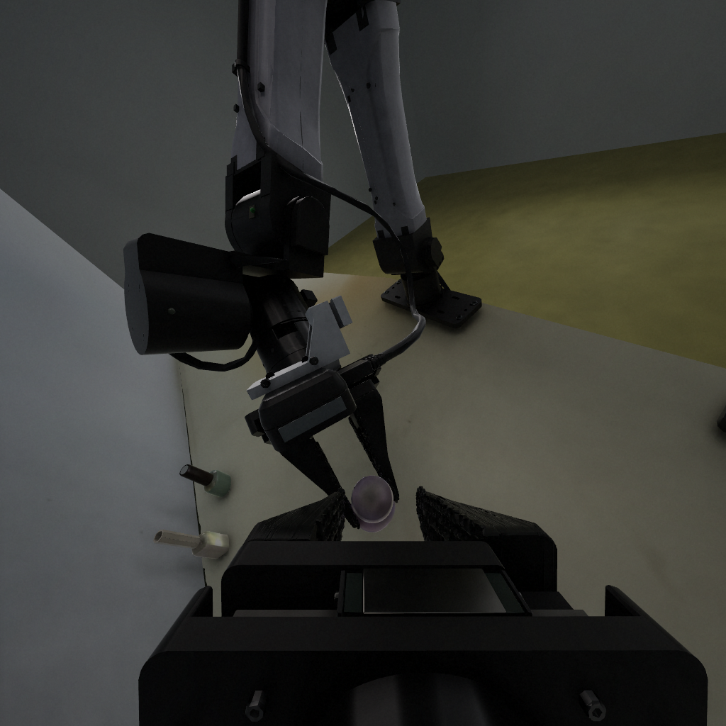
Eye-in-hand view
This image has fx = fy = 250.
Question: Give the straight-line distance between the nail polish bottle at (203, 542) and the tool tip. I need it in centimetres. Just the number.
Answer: 28.3

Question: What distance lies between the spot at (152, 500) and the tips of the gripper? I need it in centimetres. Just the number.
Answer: 35.7

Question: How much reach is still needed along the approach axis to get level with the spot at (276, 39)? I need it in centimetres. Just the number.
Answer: 2.7

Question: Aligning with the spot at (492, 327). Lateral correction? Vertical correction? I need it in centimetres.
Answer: right 19.4, up 13.3

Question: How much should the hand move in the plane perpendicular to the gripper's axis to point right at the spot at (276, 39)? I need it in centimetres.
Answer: left 6.9, up 30.0

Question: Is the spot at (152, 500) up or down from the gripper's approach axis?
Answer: down

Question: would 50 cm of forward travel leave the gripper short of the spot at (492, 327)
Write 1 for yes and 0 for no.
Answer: 0

